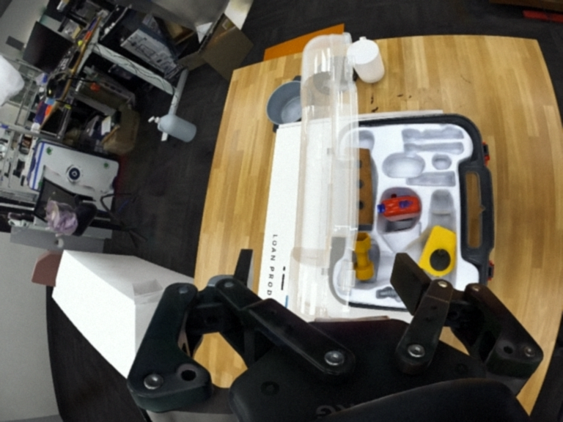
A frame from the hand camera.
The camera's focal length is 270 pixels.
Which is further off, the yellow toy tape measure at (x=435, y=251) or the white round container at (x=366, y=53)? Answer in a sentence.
The white round container is deeper.
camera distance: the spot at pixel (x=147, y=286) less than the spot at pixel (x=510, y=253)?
no
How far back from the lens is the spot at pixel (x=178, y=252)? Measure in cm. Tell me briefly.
Somewhere near 190.5cm.
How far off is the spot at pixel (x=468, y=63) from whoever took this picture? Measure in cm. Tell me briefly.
Close to 45.1cm.
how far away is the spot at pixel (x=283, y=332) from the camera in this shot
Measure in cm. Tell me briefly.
Close to 7.8cm.
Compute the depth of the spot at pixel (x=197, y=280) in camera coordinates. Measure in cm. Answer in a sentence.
The spot at pixel (x=197, y=280) sits about 74.8cm away.
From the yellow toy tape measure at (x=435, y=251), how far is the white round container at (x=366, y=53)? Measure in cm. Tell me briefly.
Roughly 43.0cm.
